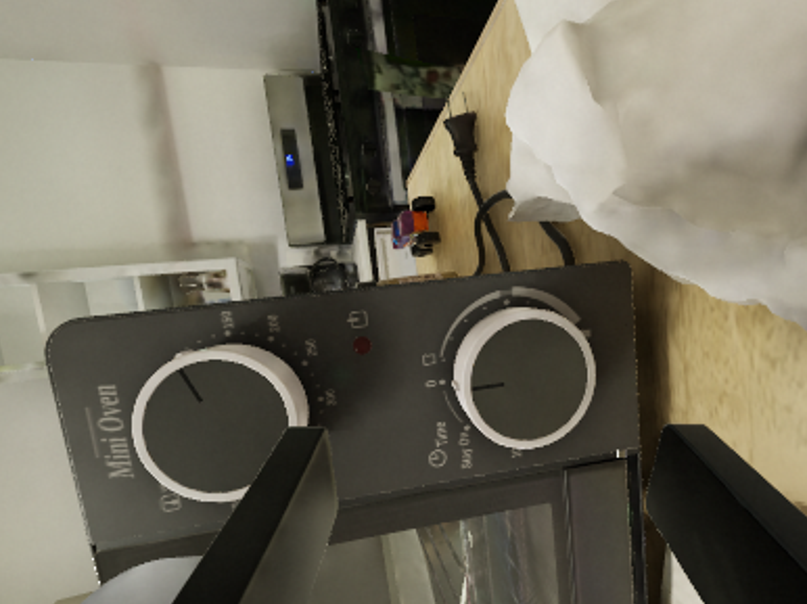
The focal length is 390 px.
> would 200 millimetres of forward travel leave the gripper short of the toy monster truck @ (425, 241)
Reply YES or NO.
YES
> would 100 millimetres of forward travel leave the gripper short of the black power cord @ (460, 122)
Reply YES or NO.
YES
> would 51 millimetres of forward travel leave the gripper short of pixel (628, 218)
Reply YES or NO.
NO
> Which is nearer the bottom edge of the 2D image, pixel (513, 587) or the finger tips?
pixel (513, 587)
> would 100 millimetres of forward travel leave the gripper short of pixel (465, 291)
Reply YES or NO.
NO
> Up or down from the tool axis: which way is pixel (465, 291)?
up
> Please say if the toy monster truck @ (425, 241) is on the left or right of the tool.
left
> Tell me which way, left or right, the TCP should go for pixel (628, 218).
right
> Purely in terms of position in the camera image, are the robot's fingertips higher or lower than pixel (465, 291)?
lower
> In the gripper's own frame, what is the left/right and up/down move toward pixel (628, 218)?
33 millimetres to the right; 45 millimetres up
